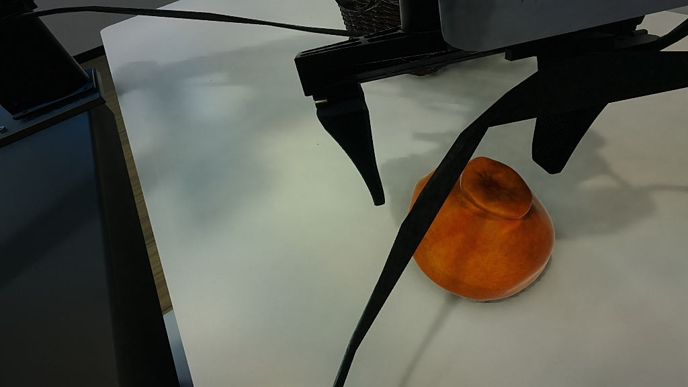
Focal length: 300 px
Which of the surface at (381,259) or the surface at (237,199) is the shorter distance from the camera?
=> The surface at (381,259)
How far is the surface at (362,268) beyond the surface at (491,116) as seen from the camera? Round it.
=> 4 inches
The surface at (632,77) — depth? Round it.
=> 4 inches
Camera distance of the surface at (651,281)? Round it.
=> 7 inches
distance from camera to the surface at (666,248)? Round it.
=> 7 inches
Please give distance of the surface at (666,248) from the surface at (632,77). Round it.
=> 5 inches
